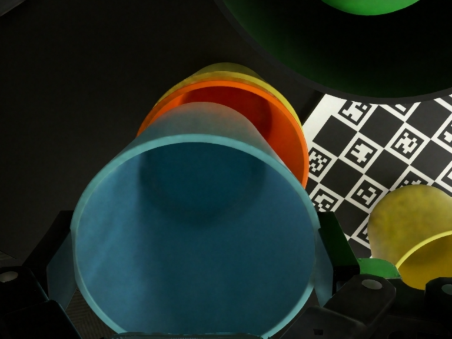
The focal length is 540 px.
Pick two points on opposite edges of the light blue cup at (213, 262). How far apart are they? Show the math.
True span: about 7.8 cm
Endpoints: (116, 155), (277, 332)
Span in the image = sqrt((277 - 116)^2 + (332 - 155)^2) = 239 px
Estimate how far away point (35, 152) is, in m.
0.34
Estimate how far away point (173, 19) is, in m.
0.31
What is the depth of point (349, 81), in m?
0.25
